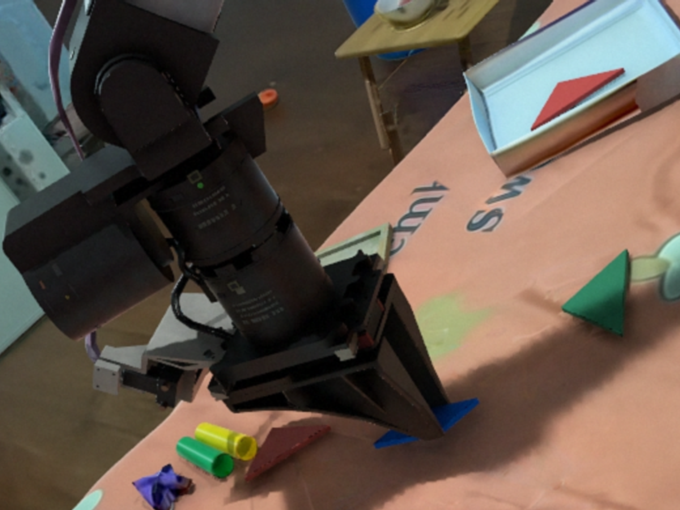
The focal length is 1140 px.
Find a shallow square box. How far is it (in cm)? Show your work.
Position in the image: (505, 102)
Edge pixels: (476, 127), (678, 24)
Size in the image = sqrt((678 - 476)^2 + (127 - 24)^2) = 227 px
Actual size: about 17.3 cm
Depth = focal length * actual size / size in the image = 1140 * 17.3 / 227 = 86.9 cm
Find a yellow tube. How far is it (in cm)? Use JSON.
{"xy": [211, 436], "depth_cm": 75.3}
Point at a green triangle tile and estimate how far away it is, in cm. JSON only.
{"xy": [590, 305], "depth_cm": 69.2}
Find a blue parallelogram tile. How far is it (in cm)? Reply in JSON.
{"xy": [446, 415], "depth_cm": 65.4}
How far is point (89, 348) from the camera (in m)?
0.661
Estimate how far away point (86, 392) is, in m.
1.960
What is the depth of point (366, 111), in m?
2.361
